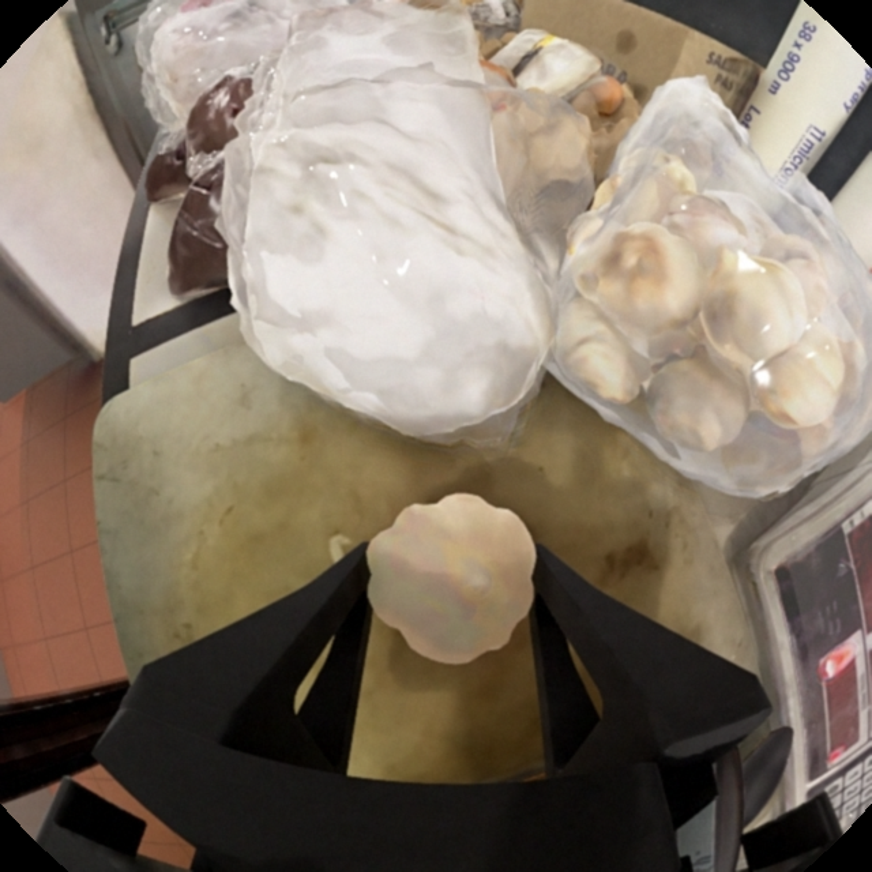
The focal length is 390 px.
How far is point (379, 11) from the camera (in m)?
0.09
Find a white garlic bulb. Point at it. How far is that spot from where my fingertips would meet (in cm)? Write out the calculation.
Where the fingertips would meet: pixel (451, 560), depth ≈ 11.1 cm
White garlic bulb: pixel (463, 602), depth ≈ 8.0 cm
Forward = object depth − fingertip depth = 8.0 − 11.1 = -3.1 cm
Right of the fingertips ≈ 0.1 cm
Down from the fingertips ≈ 0.0 cm
Distance = √(forward² + right² + down²) = √((-3.1)² + 0.1² + 0.0²) = 3.1 cm
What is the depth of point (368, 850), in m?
0.02
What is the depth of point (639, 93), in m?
0.23
